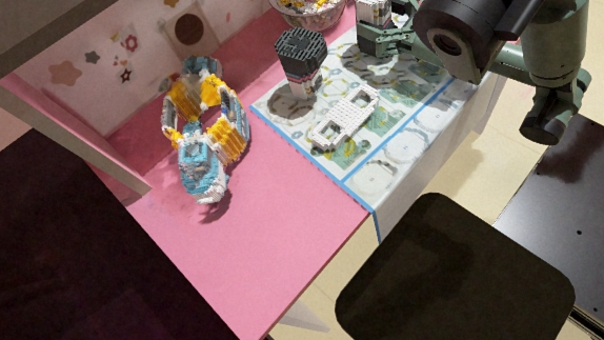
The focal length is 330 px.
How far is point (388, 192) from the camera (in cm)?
51.2
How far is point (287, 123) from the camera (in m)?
0.59
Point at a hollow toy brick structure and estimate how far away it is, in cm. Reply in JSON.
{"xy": [374, 10], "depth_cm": 54.9}
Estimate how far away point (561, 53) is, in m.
0.35
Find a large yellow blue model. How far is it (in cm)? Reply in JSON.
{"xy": [206, 178], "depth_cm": 48.3}
